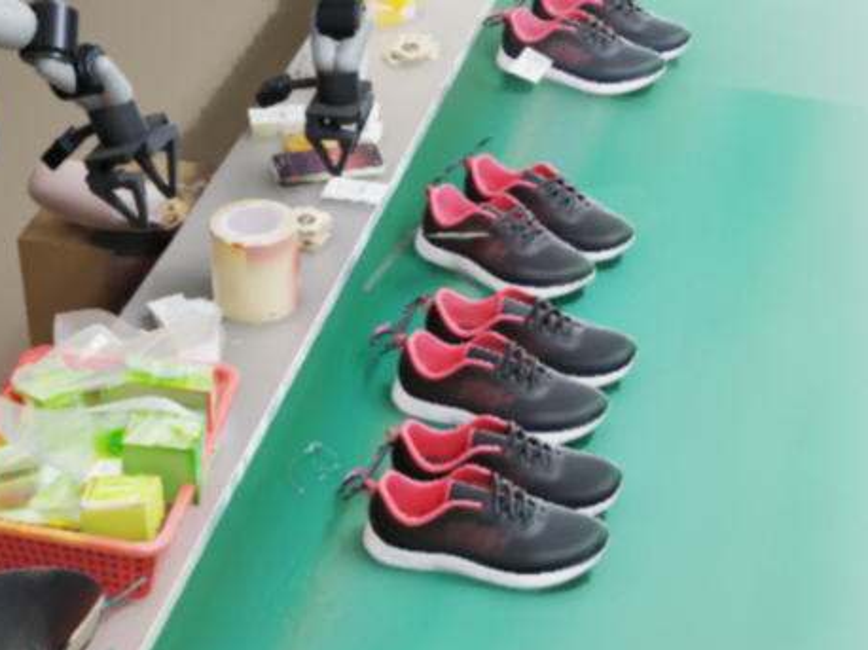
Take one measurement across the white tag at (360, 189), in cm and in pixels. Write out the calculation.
True size ≈ 7.9 cm
Opposite edges: (328, 185), (384, 193)
Apparent size = √((384 - 328)² + (193 - 185)²) = 57 px
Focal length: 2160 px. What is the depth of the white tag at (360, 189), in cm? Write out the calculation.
Depth = focal length · true size / apparent size = 2160 · 7.9 / 57 = 299.4 cm
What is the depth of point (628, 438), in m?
2.457
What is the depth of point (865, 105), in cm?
308.9
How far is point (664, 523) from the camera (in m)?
2.327
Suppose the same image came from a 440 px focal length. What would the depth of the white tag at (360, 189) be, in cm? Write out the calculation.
Depth = focal length · true size / apparent size = 440 · 7.9 / 57 = 61.0 cm
